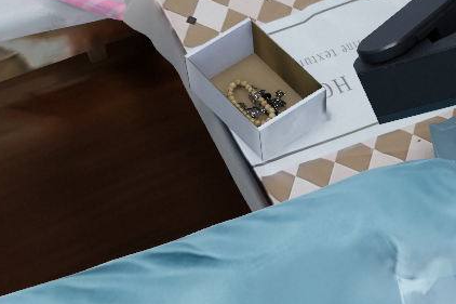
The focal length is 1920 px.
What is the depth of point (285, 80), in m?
2.835
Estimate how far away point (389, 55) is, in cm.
241.3
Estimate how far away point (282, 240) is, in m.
2.457
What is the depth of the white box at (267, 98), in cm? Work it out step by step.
True size ≈ 19.9 cm
Edges: (209, 40), (304, 135)
Apparent size = √((304 - 209)² + (135 - 40)²) = 134 px
Distance from the camera = focal length × true size / apparent size = 1920 × 19.9 / 134 = 285.1 cm
